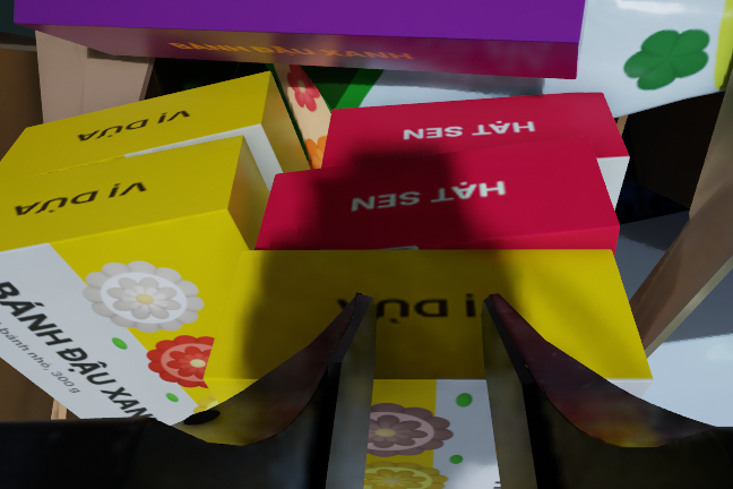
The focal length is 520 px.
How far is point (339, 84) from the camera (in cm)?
28.3
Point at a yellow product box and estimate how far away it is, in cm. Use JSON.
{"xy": [206, 110], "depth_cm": 24.9}
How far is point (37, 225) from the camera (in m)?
0.208
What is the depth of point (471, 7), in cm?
17.0
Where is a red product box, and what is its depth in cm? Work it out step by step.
Location: (531, 200)
Endpoints: (270, 190), (609, 195)
Size in pixels = √((609 − 270)² + (195 − 190)²) = 339 px
Physical size ≈ 13.5 cm
Depth = focal length × physical size / size in pixels = 520 × 13.5 / 339 = 20.7 cm
